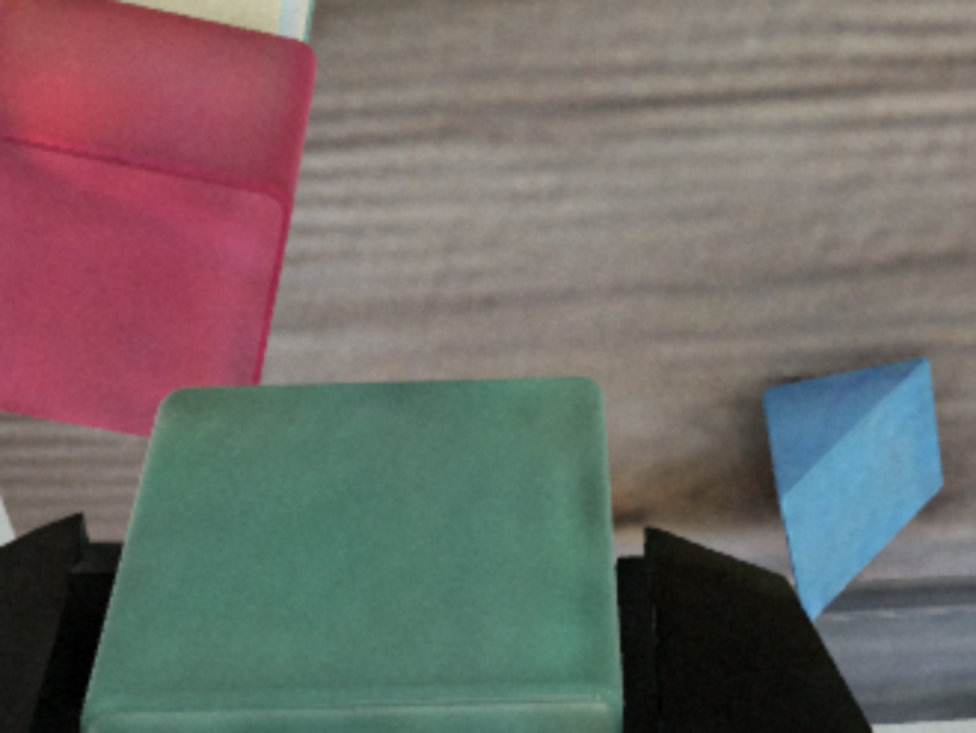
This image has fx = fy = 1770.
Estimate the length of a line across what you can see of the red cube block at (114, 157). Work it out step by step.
Real size ≈ 4.0 cm
Edge pixels: (65, 420), (143, 6)
Apparent size = sqrt((143 - 65)^2 + (420 - 6)^2) = 421 px
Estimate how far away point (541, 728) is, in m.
0.096
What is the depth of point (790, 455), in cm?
29.2
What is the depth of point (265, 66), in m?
0.164
